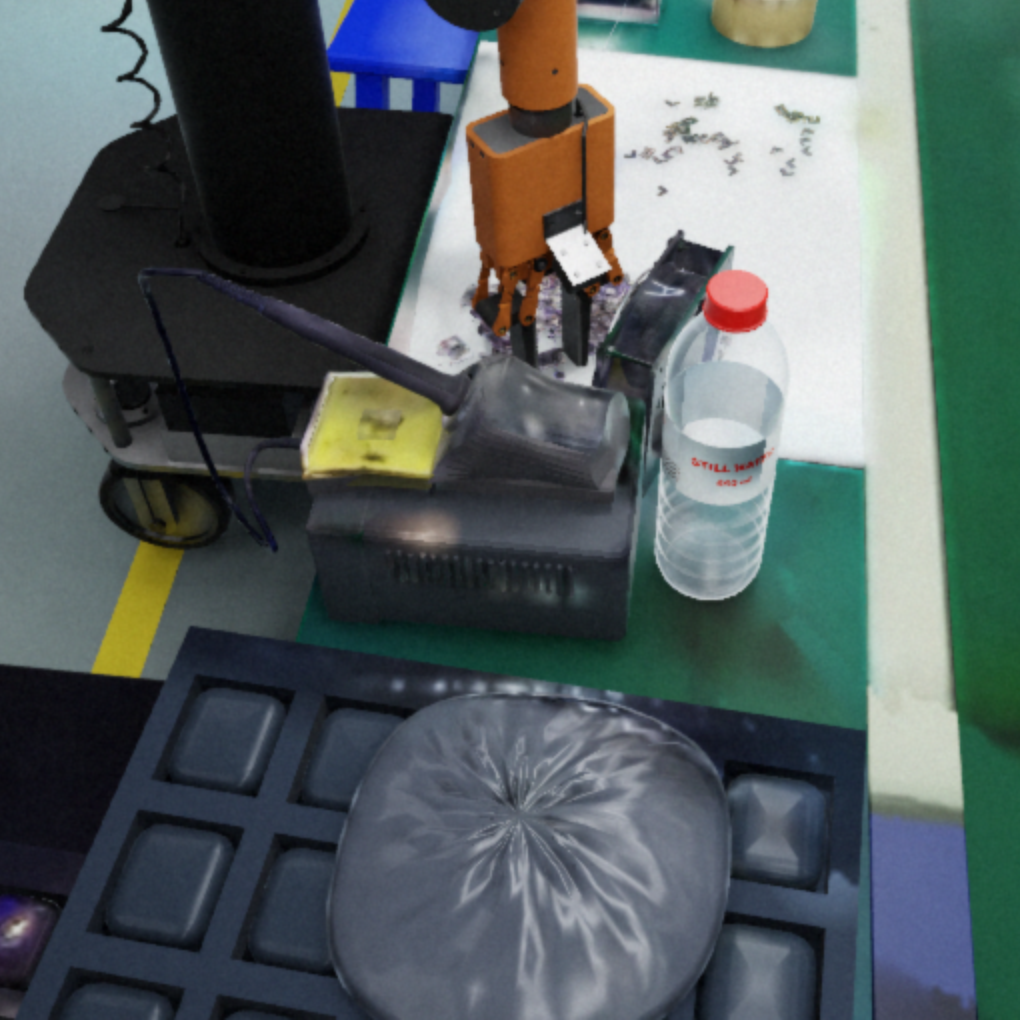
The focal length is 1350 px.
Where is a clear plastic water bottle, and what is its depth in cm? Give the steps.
Location: (725, 379)
Opposite edges: (662, 452), (775, 462)
Size in the image = √((775 - 662)² + (462 - 452)²) = 113 px
Real size ≈ 6.1 cm
Depth = focal length · real size / size in the image = 1350 · 6.1 / 113 = 72.9 cm
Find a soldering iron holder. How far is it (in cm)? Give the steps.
Location: (509, 449)
Opposite edges: (521, 495), (546, 376)
Size in the image = √((546 - 521)² + (495 - 376)²) = 122 px
Real size ≈ 6.7 cm
Depth = focal length · real size / size in the image = 1350 · 6.7 / 122 = 74.1 cm
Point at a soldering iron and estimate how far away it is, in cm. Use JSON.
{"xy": [411, 373], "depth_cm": 70.5}
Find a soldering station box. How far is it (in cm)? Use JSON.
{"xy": [483, 585], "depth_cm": 74.2}
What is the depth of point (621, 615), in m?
0.76
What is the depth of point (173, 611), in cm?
163.8
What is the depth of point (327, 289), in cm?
142.3
